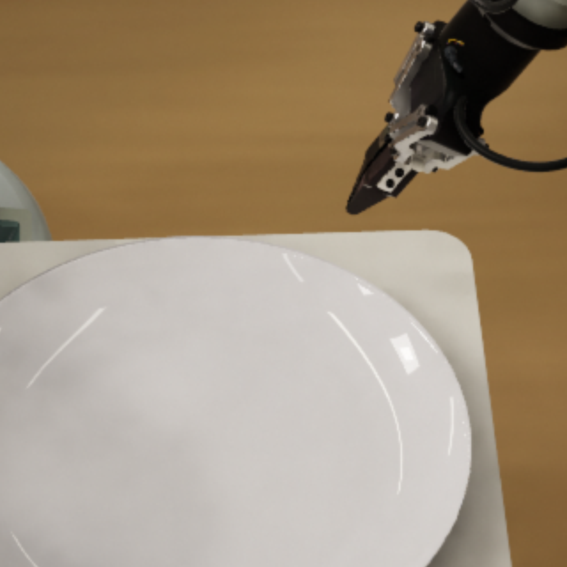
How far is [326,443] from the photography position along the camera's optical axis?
1.485 metres

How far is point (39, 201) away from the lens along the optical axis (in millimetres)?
2656

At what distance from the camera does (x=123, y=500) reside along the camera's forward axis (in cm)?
145.6

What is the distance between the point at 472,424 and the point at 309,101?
4.215ft

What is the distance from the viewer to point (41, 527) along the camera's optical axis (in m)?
1.443

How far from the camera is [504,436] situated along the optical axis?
8.036ft

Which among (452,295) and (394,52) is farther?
(394,52)

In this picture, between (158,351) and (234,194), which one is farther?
(234,194)

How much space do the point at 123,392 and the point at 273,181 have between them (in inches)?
46.52

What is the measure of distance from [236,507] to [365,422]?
0.095 meters

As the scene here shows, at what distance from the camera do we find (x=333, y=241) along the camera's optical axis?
1602mm

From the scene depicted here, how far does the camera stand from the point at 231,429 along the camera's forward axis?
149.1cm

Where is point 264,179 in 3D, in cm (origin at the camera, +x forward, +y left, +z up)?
(267.8, 1.9, 10.5)

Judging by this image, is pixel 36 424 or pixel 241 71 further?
pixel 241 71

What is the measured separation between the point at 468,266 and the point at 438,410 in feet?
0.443

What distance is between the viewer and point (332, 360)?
152.5 cm

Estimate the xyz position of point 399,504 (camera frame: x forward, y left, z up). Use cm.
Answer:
(145.0, -6.4, -12.2)
